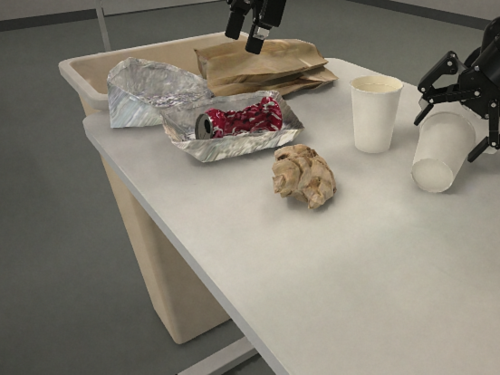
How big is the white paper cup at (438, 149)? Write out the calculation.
True size: about 12.1 cm
Endpoints: (417, 186), (460, 114)
Apparent size = sqrt((460 - 417)^2 + (186 - 114)^2) = 84 px
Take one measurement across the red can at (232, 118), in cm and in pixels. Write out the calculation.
True size: about 13.6 cm
Endpoints: (195, 123), (282, 112)
Apparent size = sqrt((282 - 195)^2 + (123 - 112)^2) = 88 px
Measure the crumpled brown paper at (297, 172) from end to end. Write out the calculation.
True size: about 9.1 cm
Endpoints: (273, 163), (336, 188)
Apparent size = sqrt((336 - 273)^2 + (188 - 163)^2) = 68 px
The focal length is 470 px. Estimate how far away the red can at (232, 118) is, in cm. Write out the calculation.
Depth = focal length * true size / apparent size = 470 * 13.6 / 88 = 72.6 cm
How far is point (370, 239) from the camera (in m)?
0.539
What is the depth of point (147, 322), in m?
1.410
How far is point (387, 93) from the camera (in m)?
0.660
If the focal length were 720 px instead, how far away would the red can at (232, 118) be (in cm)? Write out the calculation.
Depth = focal length * true size / apparent size = 720 * 13.6 / 88 = 111.3 cm
